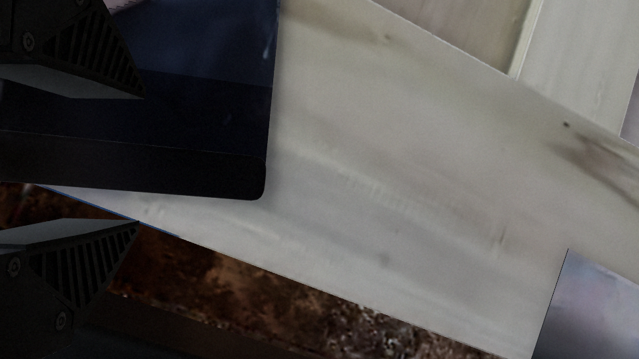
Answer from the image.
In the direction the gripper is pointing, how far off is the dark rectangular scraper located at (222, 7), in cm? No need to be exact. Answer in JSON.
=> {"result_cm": 5}
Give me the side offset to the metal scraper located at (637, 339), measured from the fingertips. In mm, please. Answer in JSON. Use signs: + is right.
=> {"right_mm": 242}
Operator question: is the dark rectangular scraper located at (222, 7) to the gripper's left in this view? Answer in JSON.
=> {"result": false}
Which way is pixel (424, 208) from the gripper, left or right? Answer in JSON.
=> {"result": "right"}
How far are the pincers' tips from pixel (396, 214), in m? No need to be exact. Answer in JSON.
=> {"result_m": 0.14}
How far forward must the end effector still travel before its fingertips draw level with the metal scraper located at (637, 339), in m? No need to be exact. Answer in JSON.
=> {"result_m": 0.15}
